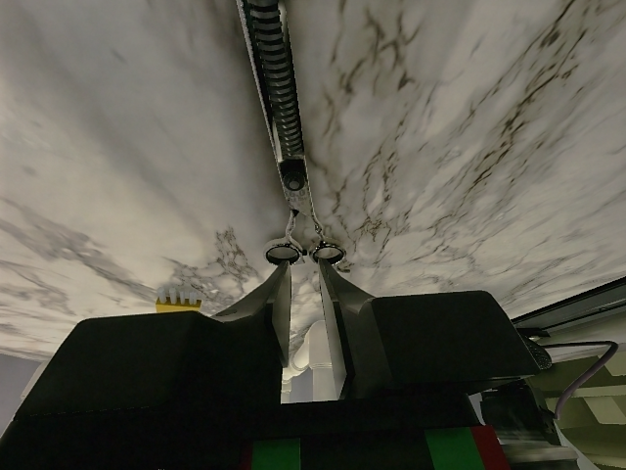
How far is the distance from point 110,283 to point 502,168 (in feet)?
0.867

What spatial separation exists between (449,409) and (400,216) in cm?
11.6

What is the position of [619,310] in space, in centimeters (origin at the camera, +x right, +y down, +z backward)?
(44.2, 10.9, -32.6)

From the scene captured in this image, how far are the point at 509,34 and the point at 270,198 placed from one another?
0.335ft

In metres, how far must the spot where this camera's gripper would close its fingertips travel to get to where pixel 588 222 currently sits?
0.188

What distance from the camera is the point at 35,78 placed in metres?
0.070

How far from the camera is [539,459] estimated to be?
0.028 m

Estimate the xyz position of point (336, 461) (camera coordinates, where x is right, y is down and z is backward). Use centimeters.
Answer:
(0.3, 2.5, -2.5)

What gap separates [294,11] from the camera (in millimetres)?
61

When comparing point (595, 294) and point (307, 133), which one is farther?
point (595, 294)

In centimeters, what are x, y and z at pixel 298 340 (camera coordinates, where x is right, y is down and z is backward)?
(-2.2, 16.4, -35.4)

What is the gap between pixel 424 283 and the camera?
8.31 inches

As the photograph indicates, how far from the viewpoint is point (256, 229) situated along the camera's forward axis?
0.134m

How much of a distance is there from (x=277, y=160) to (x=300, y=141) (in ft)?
0.038

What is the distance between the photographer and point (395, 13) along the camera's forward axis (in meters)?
0.063

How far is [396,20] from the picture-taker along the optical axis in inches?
2.53

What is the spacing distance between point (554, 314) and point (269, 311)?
45.4cm

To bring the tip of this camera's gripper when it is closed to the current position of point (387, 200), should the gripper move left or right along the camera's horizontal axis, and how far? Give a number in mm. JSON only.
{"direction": "right", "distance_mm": 45}

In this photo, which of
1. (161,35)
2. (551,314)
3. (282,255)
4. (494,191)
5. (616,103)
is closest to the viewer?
(161,35)

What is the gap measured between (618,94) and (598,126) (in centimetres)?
1.3

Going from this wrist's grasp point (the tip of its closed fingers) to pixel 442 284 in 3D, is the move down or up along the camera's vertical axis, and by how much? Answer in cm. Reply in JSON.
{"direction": "down", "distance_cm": 3.3}

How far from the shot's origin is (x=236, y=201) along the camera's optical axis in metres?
0.115

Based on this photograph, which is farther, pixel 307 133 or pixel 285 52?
pixel 307 133

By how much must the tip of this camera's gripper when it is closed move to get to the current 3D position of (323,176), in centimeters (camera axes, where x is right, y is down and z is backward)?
(1.0, -4.1, 3.9)

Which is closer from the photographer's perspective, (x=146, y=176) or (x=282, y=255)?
(x=146, y=176)

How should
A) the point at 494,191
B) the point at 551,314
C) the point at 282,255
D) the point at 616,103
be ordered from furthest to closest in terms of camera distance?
the point at 551,314 → the point at 282,255 → the point at 494,191 → the point at 616,103

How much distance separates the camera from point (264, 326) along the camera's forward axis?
0.082 metres
